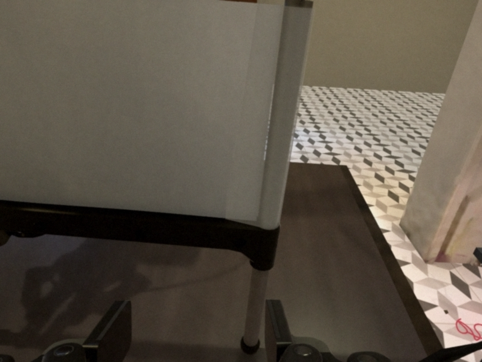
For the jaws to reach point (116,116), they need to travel 5.3 cm left, 9.8 cm up and 5.0 cm forward.
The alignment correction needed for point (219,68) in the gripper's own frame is 0.9 cm right and 12.2 cm up.
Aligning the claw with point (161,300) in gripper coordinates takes 6.3 cm left and 8.6 cm down.
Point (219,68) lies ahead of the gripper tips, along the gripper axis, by 3.5 cm.
